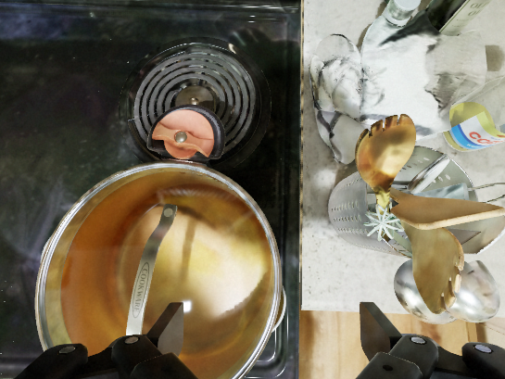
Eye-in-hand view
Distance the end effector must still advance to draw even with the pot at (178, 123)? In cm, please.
approx. 14.1 centimeters
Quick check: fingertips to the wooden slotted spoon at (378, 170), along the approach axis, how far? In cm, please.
approx. 14.1 centimeters
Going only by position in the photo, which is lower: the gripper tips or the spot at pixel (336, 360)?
the spot at pixel (336, 360)
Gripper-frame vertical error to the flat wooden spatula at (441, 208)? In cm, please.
4.9 centimeters up
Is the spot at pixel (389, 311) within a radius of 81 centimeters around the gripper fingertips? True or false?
true
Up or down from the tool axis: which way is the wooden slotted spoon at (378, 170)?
up
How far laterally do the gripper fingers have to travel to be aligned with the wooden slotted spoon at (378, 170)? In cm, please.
11.2 centimeters to the right
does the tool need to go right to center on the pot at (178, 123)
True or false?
false
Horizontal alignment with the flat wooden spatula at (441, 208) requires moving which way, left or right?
right
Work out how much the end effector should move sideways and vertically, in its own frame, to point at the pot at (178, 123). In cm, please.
9.3 centimeters to the left, 13.0 centimeters up
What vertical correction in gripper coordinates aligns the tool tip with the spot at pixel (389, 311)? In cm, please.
12.4 centimeters down
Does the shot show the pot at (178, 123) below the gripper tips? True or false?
false
